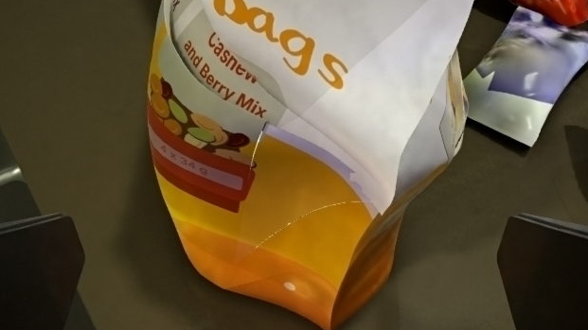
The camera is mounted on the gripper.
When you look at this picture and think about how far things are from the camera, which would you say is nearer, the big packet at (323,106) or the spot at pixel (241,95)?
The big packet at (323,106).
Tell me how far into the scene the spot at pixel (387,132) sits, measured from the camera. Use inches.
6.7 inches.
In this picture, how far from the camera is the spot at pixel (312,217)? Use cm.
26.1 centimetres.
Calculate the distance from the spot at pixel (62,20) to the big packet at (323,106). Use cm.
31.9 centimetres.
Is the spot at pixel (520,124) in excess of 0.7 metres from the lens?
No.
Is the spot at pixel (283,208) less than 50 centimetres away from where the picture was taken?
Yes.
